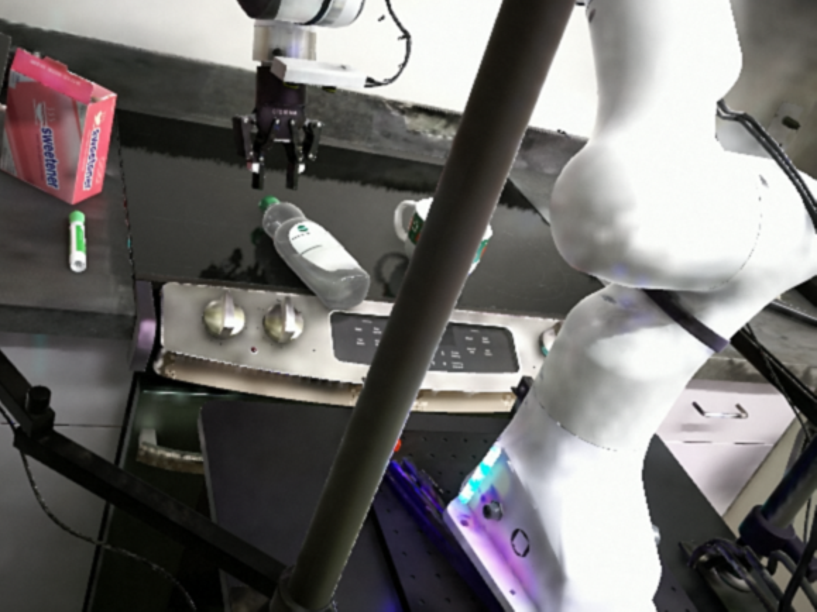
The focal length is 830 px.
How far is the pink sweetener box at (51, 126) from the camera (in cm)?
107.3
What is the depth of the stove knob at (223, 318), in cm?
102.8
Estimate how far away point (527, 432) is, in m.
0.726
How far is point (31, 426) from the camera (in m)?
0.665
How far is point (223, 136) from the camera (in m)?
1.471
